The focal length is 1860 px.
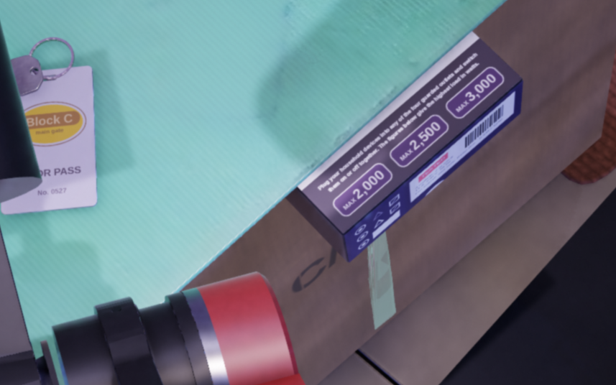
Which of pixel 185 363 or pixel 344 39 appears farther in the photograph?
pixel 344 39

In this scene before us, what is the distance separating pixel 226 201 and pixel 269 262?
28.0 cm

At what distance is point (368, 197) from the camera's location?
1.022 metres

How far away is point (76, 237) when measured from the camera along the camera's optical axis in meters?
1.023

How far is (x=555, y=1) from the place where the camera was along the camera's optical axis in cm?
132.3

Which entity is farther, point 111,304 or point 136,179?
point 136,179

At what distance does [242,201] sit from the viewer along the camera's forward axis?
1.023 meters

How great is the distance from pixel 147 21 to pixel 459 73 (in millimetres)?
181

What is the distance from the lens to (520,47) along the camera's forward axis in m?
1.342

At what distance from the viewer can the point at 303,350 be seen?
1.510 m

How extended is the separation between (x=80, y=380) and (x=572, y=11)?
760 millimetres

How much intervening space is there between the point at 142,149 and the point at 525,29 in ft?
1.265

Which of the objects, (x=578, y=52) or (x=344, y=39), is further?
(x=578, y=52)

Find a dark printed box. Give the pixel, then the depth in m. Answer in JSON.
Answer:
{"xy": [474, 94], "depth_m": 1.039}

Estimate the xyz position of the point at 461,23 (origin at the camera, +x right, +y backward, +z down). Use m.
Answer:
(0.086, -1.052, -0.095)

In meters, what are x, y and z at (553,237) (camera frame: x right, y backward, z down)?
(0.217, -1.654, 0.040)

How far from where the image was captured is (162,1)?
3.511 feet

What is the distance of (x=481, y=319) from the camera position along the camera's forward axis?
5.353 ft
